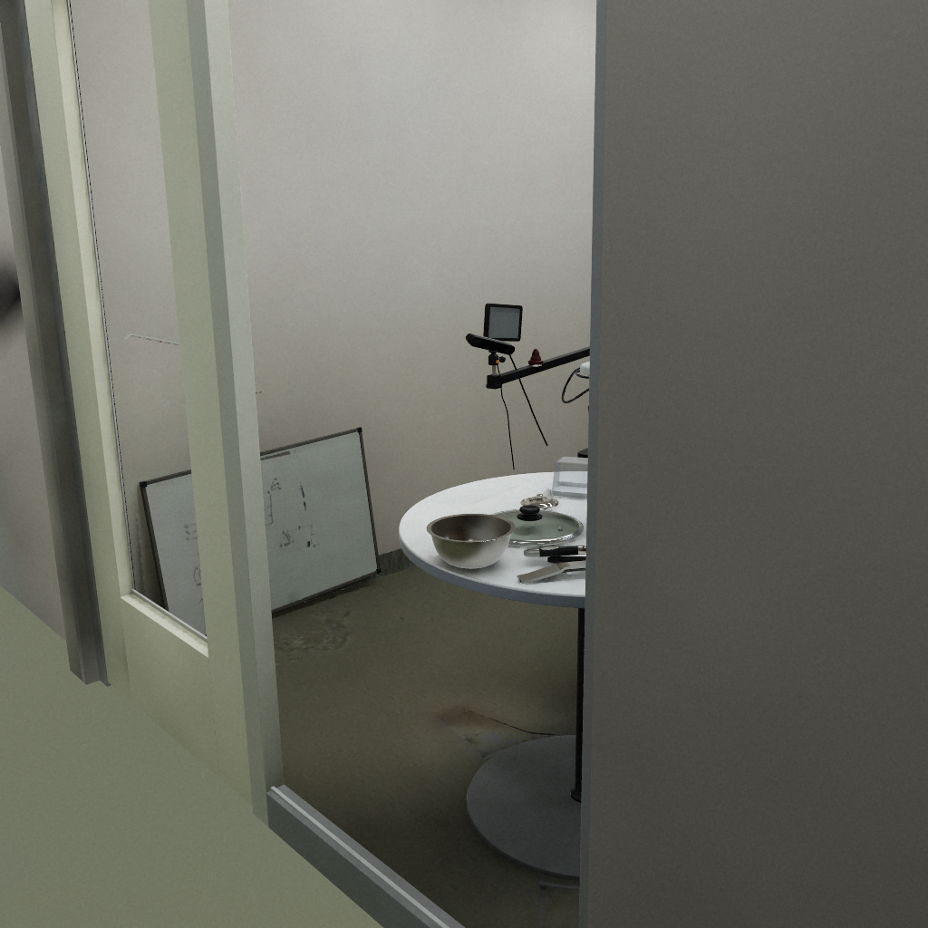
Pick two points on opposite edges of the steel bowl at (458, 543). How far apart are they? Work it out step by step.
Physical size ~ 15.7 cm
Edges: (432, 541), (509, 541)
Size in the image = 509 - 432 = 77 px
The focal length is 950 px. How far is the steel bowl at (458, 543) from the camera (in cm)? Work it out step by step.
Distance from the camera = focal length * physical size / size in the image = 950 * 15.7 / 77 = 193.7 cm
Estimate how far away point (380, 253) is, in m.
3.673
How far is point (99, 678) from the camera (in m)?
3.112
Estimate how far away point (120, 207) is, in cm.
297.4
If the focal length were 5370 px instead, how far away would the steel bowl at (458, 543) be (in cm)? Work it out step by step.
Distance from the camera = focal length * physical size / size in the image = 5370 * 15.7 / 77 = 1094.9 cm
